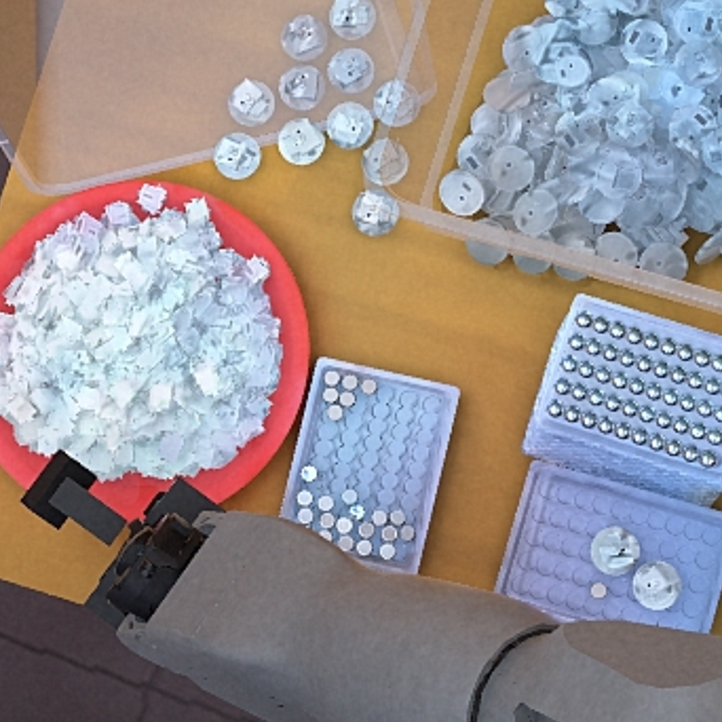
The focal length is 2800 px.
Operator: So how far away from us is the pale plastic tray located at <701, 549> in this picture? Report lengths in m. A rough figure will do.
Robot: 1.9 meters
Operator: Is the point at <207, 533> or the point at <486, 83> the nearer one?
Robot: The point at <207, 533>
Operator: Distance of the point at <465, 435> from the lens? Report lengths in m. A rough figure will do.
Robot: 1.9 meters
Operator: Depth of the point at <108, 319> from the viewer? Report lengths in m. A rough figure will do.
Robot: 1.9 meters
Operator: How far away does the point at <239, 353> sit from the point where this was shot? Report lengths in m. A rough figure will do.
Robot: 1.9 meters
Operator: The point at <193, 558> is how far from the camera? Report lengths in m. A rough figure will do.
Robot: 1.6 meters
